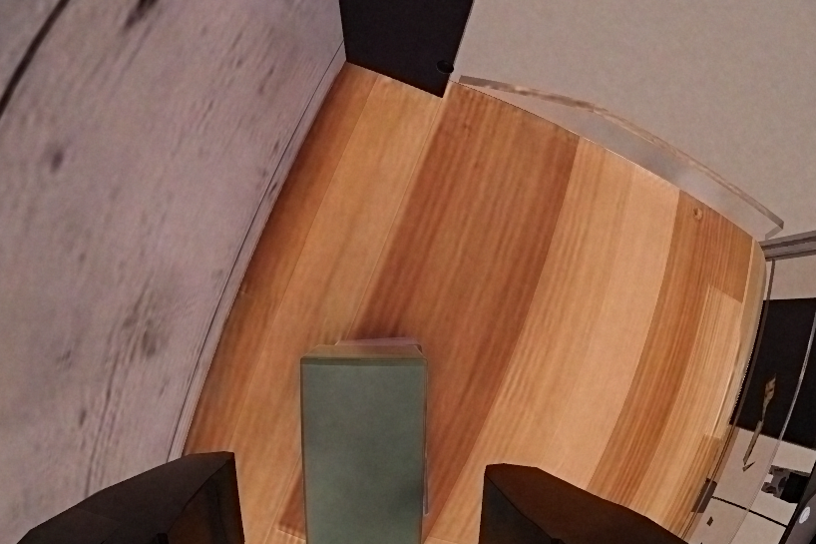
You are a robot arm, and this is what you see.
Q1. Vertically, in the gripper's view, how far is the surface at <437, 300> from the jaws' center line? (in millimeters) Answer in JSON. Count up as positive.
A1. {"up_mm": 46}

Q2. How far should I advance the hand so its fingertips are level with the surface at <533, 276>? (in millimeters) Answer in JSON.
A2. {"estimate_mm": 71}

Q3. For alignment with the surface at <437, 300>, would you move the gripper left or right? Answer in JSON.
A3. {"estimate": "right"}

